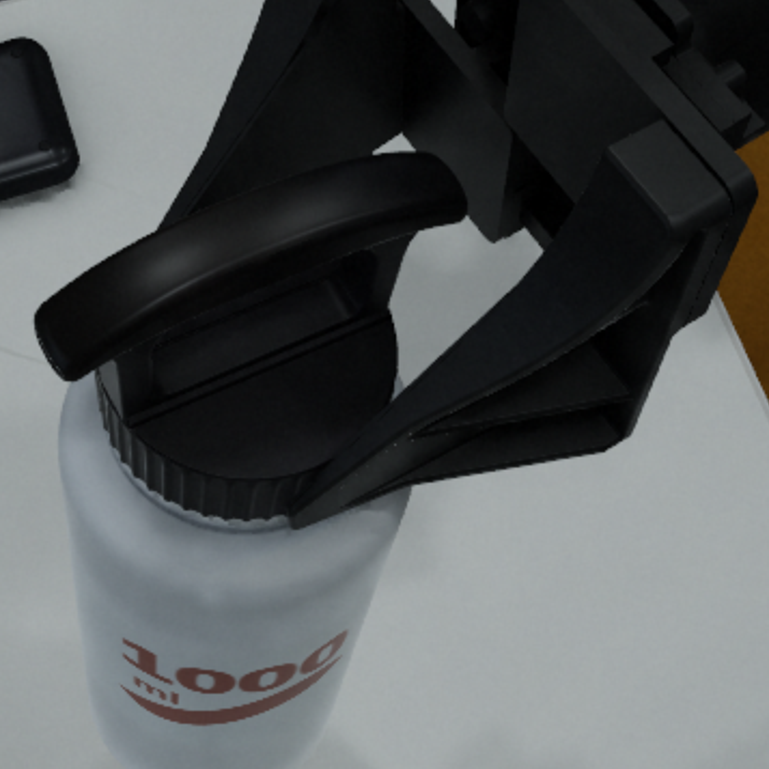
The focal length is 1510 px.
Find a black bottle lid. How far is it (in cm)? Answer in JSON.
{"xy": [238, 315], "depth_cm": 33.9}
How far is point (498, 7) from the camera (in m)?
0.32
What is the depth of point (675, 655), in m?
0.64
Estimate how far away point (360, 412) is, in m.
0.33
